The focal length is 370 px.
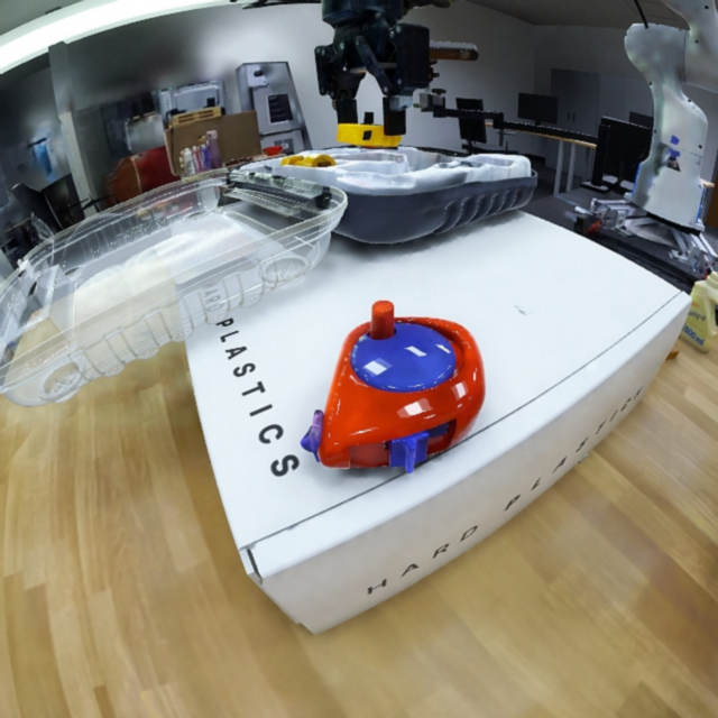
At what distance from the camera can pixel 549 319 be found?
177 millimetres

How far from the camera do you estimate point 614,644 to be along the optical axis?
12.7 cm

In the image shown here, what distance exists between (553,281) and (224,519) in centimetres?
26.6

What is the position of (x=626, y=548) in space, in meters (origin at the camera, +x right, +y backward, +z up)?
(0.175, -0.172, -0.124)

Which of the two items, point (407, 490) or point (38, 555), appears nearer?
point (407, 490)

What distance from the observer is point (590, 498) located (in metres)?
0.206

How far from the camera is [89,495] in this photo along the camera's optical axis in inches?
8.85

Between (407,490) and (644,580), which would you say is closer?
(407,490)

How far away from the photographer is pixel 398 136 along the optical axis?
11.67 inches

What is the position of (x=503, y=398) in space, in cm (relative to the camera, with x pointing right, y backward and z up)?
(5.7, -13.7, -1.6)

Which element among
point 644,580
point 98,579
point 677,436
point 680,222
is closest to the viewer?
point 644,580

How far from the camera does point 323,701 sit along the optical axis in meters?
0.128

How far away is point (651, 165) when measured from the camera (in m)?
0.463

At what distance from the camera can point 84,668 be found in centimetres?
12.1

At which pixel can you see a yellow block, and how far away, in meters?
(349, 135), 0.295 meters

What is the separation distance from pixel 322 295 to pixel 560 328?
0.432 ft

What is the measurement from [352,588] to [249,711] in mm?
105

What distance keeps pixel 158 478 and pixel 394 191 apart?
267 mm
